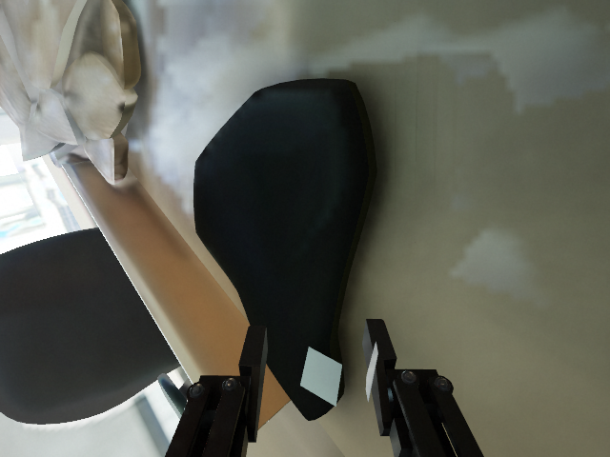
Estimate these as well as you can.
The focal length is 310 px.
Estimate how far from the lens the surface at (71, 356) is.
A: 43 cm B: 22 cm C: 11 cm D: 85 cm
D
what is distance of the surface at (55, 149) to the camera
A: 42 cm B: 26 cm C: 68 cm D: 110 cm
A
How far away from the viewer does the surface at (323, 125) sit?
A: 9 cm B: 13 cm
B
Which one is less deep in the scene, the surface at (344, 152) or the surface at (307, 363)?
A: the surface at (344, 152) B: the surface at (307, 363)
A
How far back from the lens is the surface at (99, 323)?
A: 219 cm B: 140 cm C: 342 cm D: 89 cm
D
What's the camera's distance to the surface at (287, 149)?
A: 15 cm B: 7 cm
A
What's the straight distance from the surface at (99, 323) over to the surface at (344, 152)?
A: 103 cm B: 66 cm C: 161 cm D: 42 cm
A
